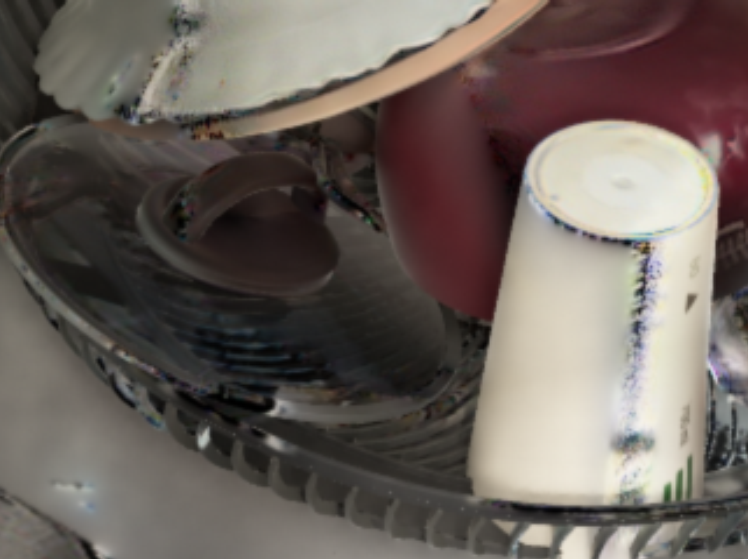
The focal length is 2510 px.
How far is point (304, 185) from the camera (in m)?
0.939
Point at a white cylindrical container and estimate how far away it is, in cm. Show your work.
Pixel: (583, 432)
Opposite edges: (496, 308), (710, 319)
Span in pixels = √((710 − 496)² + (319 − 308)²) = 214 px
Actual span ≈ 7.3 cm
Distance from the camera = focal length × actual span ÷ span in pixels = 2510 × 7.3 ÷ 214 = 85.6 cm
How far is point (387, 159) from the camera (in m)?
0.964
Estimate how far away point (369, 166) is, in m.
1.059
